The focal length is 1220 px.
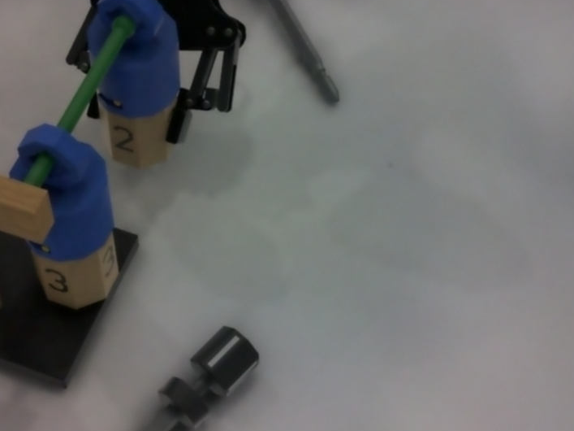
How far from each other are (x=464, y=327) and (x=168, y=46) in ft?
0.748

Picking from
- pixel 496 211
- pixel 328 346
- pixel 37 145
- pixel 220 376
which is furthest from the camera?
pixel 496 211

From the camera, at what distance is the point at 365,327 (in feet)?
2.257

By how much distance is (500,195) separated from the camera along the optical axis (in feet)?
2.433

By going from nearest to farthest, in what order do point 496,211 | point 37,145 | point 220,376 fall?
point 37,145 → point 220,376 → point 496,211

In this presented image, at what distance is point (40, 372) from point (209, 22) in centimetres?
21.5

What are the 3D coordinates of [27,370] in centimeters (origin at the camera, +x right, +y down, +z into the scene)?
(-14.1, 8.4, 65.6)

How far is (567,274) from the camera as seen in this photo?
713 millimetres

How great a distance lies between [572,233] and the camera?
2.389ft

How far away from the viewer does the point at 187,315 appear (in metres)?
0.687

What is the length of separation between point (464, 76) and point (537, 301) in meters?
0.169

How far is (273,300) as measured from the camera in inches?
27.37

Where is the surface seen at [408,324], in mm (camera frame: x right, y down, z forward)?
(69, 62, 690)

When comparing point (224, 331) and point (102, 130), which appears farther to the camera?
point (102, 130)

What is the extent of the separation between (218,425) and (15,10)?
0.330m

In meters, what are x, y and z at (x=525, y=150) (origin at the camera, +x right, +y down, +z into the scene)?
(0.148, -0.041, 0.761)

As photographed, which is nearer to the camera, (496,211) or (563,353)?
(563,353)

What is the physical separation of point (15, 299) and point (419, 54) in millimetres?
310

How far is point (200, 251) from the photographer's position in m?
0.711

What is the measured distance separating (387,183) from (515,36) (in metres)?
0.151

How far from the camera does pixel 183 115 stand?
27.30 inches

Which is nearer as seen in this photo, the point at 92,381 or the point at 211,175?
the point at 92,381

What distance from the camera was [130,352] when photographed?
67.3 cm
